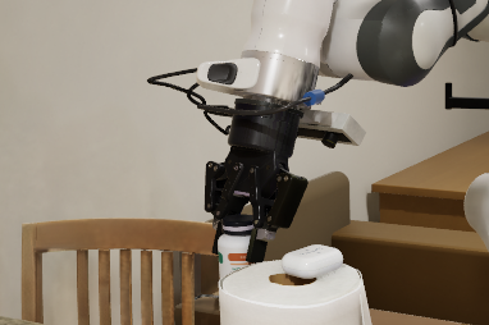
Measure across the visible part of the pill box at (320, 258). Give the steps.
True size ≈ 6.1 cm
Edge pixels: (283, 270), (341, 252)
Size in the image = √((341 - 283)² + (270 - 252)²) = 61 px
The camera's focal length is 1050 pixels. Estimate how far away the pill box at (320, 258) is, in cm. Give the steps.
Distance = focal length × true size / size in the image = 1050 × 6.1 / 61 = 105.0 cm
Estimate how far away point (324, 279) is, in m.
1.02
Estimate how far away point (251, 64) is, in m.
1.13
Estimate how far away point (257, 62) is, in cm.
113.2
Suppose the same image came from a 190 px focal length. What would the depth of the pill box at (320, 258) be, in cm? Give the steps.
Distance = focal length × true size / size in the image = 190 × 6.1 / 61 = 19.0 cm
